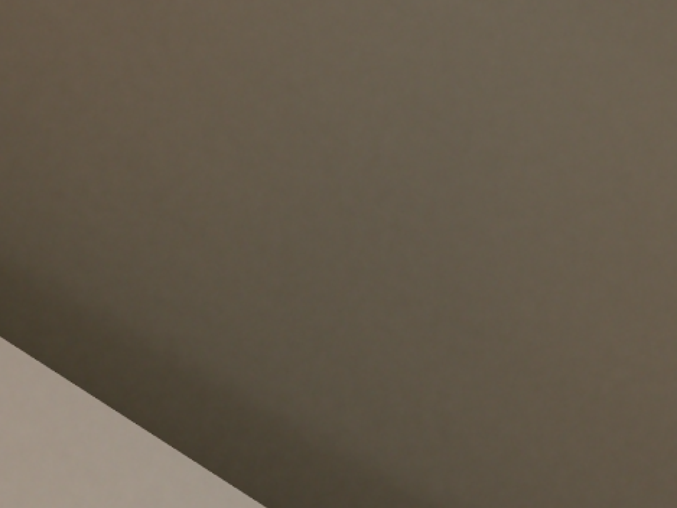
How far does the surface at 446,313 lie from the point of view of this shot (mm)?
523
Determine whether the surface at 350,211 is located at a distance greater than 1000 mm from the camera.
Nope.
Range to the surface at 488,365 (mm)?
518
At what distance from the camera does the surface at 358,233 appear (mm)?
536
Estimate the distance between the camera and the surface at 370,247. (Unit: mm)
535
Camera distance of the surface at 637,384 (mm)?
486
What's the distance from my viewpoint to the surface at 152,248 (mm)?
599
